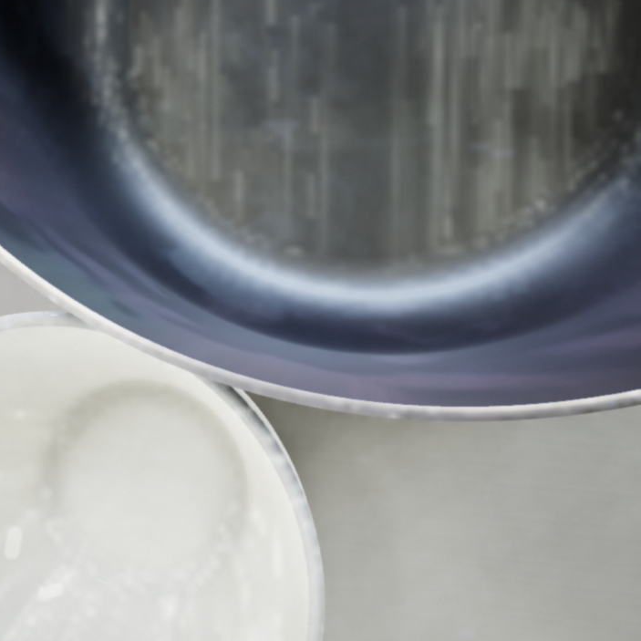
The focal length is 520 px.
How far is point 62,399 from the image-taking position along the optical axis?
175 mm

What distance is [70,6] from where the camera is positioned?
174 mm

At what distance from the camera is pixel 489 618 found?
19.6 cm

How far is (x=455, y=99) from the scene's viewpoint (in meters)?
0.187

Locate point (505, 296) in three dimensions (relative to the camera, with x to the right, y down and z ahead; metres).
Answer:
(0.057, -0.008, 0.178)

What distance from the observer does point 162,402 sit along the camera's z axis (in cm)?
18.6

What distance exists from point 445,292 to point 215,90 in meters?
0.109

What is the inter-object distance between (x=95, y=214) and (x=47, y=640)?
0.141m

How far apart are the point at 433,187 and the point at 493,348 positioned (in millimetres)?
68

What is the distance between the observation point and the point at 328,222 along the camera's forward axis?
0.187 meters

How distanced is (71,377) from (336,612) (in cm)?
12.9

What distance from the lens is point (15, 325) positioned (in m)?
0.115

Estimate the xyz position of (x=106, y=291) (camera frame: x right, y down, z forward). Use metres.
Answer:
(-0.046, -0.006, 0.104)

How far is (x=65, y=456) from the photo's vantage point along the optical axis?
0.609 feet

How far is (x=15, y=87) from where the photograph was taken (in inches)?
5.81

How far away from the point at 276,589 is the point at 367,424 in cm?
6.6

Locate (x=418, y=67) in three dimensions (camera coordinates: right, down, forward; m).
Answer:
(0.032, -0.088, 0.186)
